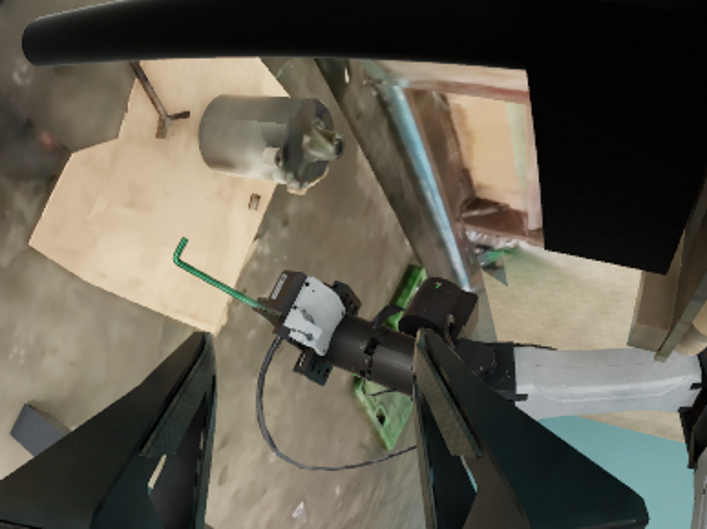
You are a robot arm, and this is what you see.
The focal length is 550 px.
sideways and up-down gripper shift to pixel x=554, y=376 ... right 21cm; down 24cm
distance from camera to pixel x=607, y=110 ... 18cm
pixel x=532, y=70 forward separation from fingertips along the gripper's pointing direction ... 8cm
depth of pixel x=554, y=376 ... 45cm
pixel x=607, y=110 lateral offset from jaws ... right 10cm
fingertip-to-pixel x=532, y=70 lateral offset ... right 7cm
